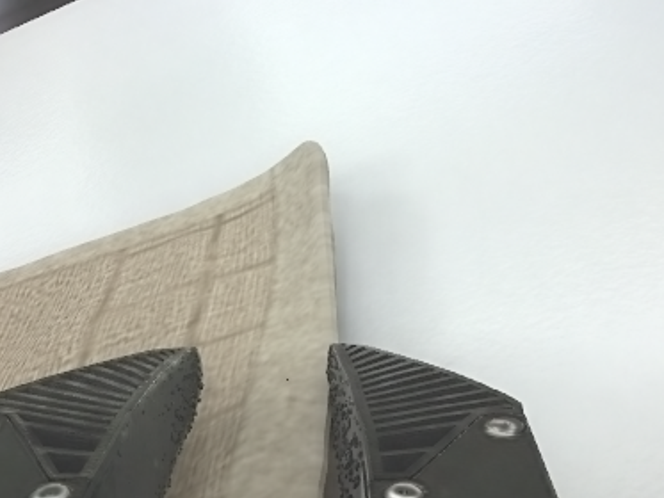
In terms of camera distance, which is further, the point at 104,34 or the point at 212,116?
the point at 104,34

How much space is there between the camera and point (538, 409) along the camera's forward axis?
196 mm

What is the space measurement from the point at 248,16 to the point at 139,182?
11.1 cm

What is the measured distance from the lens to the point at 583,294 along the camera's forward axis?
21.7cm

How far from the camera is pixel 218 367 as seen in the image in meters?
0.211

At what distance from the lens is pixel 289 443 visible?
0.180 meters

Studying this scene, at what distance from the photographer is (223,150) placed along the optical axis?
0.326 m

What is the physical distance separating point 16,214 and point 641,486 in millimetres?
247

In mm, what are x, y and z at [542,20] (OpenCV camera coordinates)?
(69, -76, 317)

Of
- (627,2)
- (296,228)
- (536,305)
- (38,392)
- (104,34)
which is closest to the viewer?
(38,392)

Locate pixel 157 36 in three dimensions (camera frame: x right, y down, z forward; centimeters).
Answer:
(-7.7, -9.4, 42.5)

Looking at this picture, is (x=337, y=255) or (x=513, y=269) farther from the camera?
(x=337, y=255)

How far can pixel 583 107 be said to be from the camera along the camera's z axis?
27.1cm

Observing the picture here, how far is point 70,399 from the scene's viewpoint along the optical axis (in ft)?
0.519

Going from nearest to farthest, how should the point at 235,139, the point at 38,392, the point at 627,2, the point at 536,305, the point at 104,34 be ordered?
the point at 38,392 → the point at 536,305 → the point at 627,2 → the point at 235,139 → the point at 104,34

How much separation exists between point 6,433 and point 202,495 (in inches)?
1.84

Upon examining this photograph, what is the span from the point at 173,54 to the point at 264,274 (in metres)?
0.194

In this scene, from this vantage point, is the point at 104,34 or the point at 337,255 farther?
the point at 104,34

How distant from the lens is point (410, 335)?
8.90 inches

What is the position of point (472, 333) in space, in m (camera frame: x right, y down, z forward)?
(0.032, 0.020, 0.219)

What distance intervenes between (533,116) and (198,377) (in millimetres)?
136

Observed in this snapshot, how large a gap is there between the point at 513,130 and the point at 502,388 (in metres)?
0.097

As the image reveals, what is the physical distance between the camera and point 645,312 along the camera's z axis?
0.206 m
